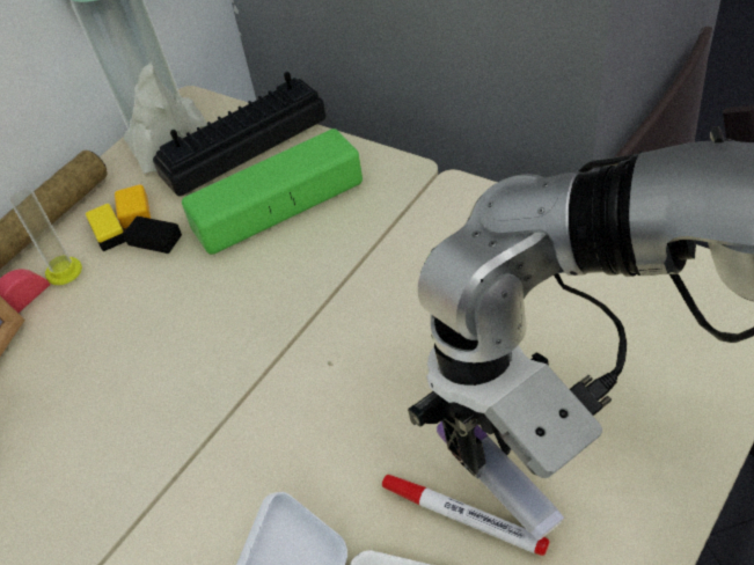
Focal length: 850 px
What's the overall length of the green box near [247, 192]?
Answer: It's about 193 mm long.
I'd like the distance from the camera to the long black bar near [275, 126].
Answer: 970 mm or so.
What's the actual width across the green box near [247, 192]?
Answer: Around 67 mm, I'd say.
